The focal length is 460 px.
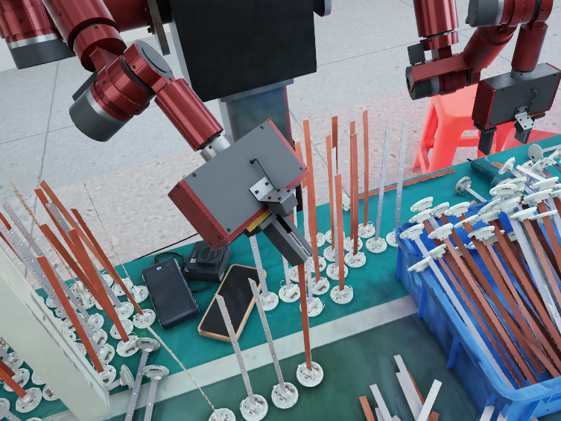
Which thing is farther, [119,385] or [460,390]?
[119,385]

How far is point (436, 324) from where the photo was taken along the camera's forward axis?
2.448ft

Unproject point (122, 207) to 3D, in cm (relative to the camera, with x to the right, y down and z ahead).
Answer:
(-79.5, -1.5, 229.6)

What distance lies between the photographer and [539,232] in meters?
0.758

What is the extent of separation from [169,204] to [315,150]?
0.826m

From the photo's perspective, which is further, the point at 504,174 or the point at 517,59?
the point at 504,174

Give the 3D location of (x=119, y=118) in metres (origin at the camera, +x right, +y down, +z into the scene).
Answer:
(-0.187, -0.106, 0.529)

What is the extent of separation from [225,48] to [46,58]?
33.7cm

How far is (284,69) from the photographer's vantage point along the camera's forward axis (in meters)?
0.999

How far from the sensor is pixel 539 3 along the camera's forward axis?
2.445 feet

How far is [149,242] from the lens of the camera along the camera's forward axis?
2.084 m

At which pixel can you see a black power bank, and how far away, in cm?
(173, 313), 84.1 cm

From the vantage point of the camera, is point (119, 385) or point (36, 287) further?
point (36, 287)

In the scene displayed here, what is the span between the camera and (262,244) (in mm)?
975

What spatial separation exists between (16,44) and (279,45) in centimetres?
49.8

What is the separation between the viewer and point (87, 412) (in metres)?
0.715

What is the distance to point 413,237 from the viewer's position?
2.397 feet

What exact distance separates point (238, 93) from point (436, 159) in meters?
1.125
